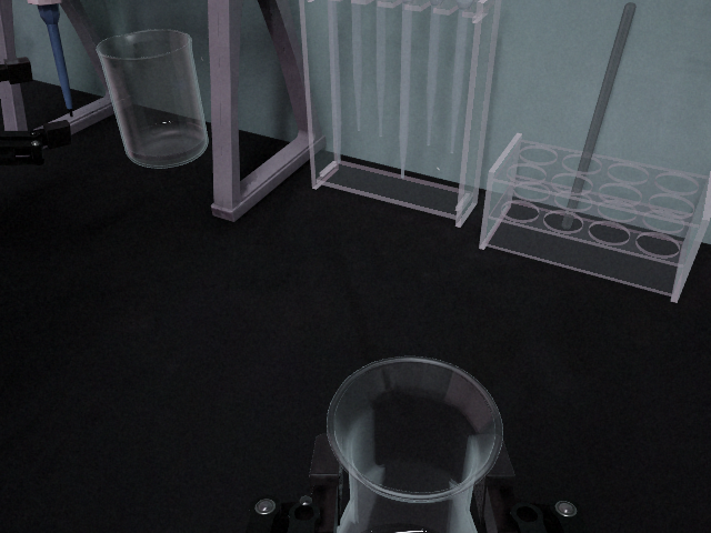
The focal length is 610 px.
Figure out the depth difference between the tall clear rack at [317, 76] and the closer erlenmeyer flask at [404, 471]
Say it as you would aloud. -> Thirty-four centimetres.
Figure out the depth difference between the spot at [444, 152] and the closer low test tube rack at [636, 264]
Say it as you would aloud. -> Eleven centimetres.
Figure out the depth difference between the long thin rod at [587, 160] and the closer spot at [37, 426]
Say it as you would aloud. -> Eleven centimetres.
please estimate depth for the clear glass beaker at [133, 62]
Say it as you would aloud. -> Fifty-six centimetres.
